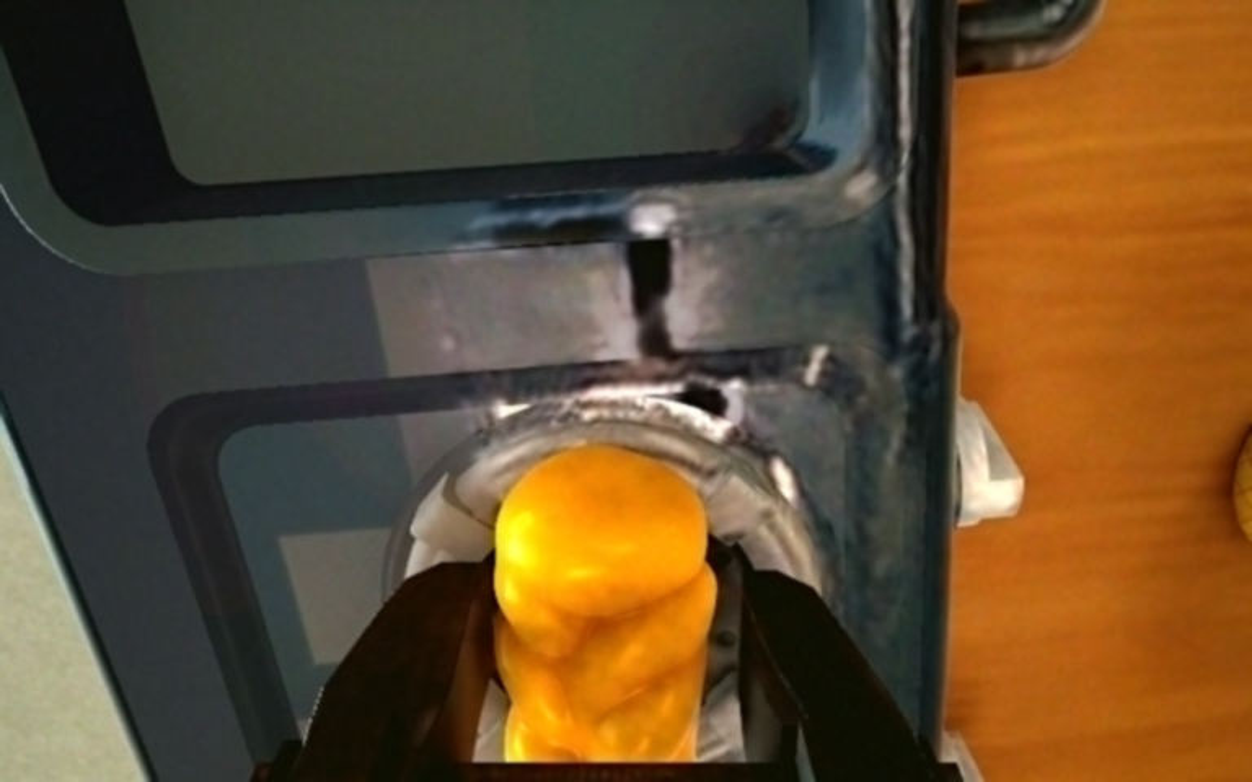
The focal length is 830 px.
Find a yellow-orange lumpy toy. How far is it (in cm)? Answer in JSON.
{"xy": [602, 559], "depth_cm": 12.3}
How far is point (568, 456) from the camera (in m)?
0.139
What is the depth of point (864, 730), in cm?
11.5
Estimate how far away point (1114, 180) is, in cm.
17.6
